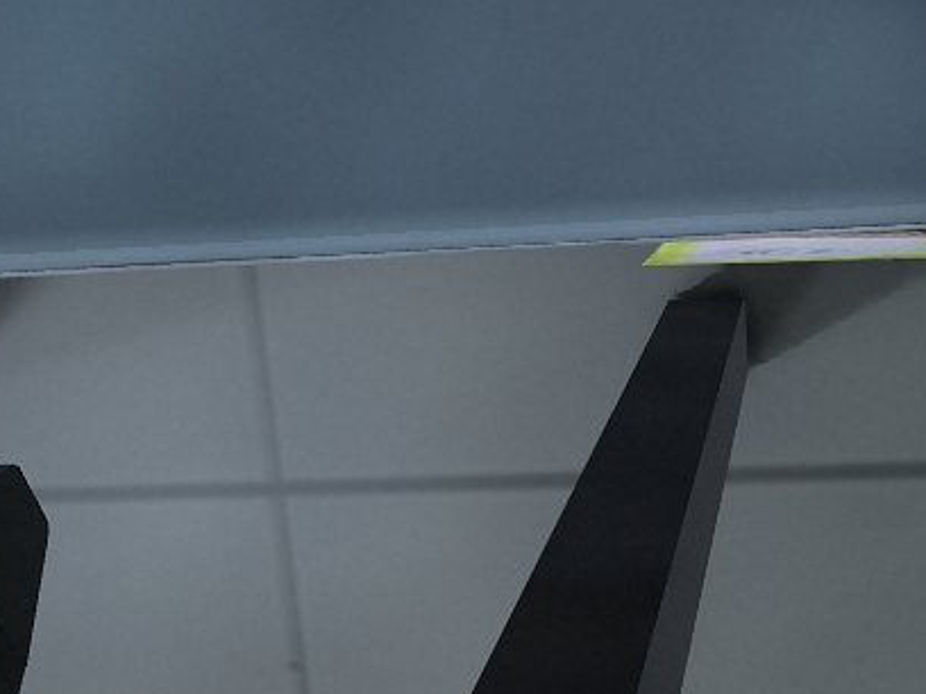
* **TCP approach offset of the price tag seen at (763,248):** 0.102 m
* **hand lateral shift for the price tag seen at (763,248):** Right by 0.040 m
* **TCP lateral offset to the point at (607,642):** Right by 0.017 m
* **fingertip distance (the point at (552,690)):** 0.366 m
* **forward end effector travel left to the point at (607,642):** 0.166 m
